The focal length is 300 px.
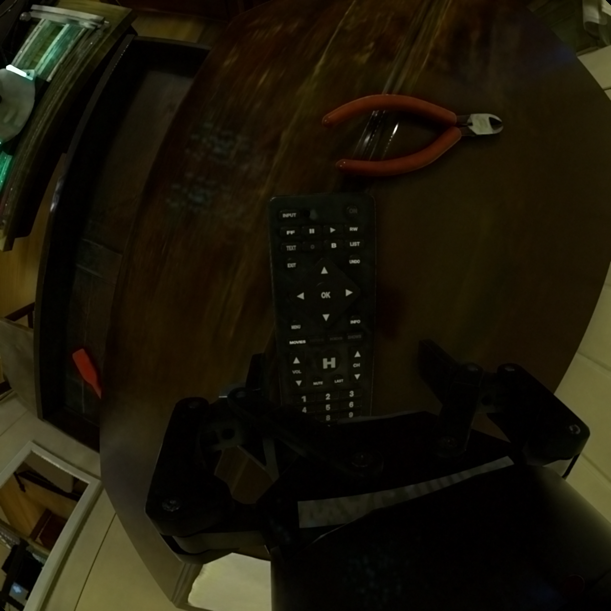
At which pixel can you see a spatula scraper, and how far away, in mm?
(89,375), 554 mm

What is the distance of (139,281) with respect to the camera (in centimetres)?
32.5

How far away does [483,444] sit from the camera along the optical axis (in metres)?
0.074

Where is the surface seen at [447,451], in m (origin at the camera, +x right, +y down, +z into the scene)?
(0.038, 0.039, 0.067)

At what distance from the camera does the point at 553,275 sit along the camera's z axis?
7.21 inches

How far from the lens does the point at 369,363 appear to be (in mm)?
161

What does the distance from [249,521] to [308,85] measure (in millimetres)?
253

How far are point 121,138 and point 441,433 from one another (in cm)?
66.2

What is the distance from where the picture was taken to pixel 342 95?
0.161 metres

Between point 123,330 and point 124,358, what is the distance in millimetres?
40

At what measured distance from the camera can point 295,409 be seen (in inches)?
3.65

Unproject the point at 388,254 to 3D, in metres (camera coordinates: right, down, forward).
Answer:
(0.049, -0.030, 0.169)

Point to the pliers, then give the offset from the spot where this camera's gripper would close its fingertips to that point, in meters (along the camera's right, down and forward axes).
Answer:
(447,138), offset (0.063, -0.126, -0.031)

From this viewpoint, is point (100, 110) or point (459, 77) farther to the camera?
point (100, 110)

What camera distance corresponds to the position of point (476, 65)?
13.5 centimetres

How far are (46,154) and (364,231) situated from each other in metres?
0.727

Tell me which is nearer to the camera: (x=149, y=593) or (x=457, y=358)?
(x=457, y=358)

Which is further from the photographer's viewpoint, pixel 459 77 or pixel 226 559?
pixel 226 559

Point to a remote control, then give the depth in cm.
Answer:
[319,286], 14.7 cm

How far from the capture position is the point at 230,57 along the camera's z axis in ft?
0.859
